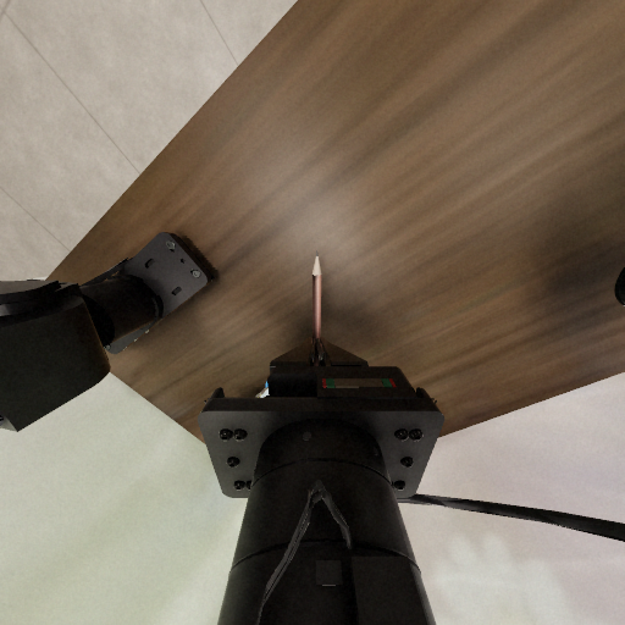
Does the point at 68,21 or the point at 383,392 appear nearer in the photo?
the point at 383,392

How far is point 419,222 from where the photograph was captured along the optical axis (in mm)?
218

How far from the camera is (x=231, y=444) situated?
0.082 m

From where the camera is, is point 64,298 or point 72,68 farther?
point 72,68

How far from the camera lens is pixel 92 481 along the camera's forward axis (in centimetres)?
24.2

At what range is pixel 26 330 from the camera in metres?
0.113

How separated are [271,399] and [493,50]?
0.336m

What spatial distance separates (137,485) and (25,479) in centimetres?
11.5

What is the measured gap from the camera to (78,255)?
0.242m

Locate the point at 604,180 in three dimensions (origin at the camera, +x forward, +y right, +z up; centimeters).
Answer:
(19.8, 31.5, 14.3)

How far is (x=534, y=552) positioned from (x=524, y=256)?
0.334 metres

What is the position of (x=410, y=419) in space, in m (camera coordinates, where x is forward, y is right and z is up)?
(0.076, 0.040, -0.044)

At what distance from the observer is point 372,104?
18.0cm

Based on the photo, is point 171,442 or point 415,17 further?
point 171,442

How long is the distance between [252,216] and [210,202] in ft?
0.162

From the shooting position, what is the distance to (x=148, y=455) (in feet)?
0.993

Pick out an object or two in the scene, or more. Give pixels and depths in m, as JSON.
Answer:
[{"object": "pink pencil", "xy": [317, 330], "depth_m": 0.165}]

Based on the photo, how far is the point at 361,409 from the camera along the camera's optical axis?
74mm
